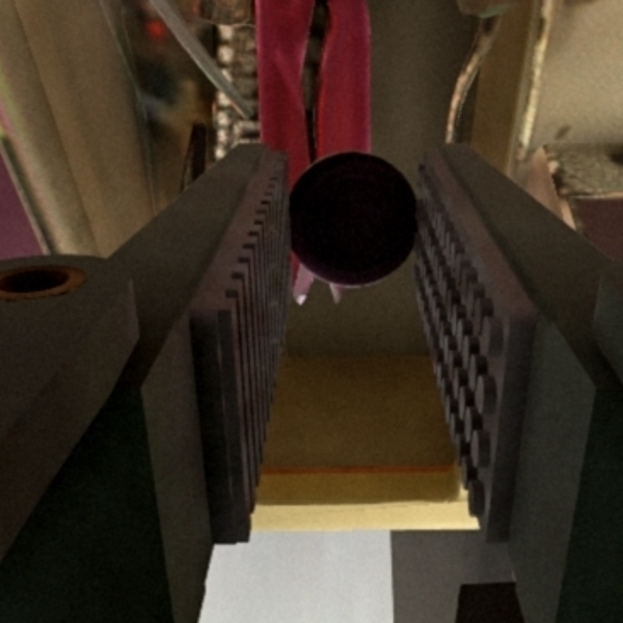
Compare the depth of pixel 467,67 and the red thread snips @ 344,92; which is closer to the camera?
Pixel 467,67.

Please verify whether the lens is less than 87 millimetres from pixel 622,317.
Yep.

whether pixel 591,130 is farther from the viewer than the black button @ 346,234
Yep.

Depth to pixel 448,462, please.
260 millimetres.

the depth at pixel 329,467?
263 millimetres.

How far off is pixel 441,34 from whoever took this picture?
192 millimetres.

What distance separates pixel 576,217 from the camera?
135 millimetres.

